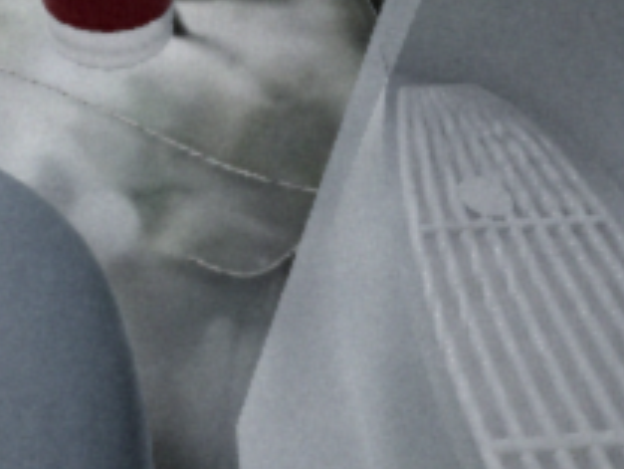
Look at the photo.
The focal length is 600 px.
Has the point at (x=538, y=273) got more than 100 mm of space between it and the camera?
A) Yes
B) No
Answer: A)
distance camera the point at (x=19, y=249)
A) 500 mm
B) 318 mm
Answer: B)
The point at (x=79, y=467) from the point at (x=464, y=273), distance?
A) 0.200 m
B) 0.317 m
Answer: A)
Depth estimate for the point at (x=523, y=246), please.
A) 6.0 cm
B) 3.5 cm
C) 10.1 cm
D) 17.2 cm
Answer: D)
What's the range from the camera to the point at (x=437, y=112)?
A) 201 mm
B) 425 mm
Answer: A)
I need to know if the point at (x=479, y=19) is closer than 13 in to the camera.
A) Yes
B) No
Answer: A)
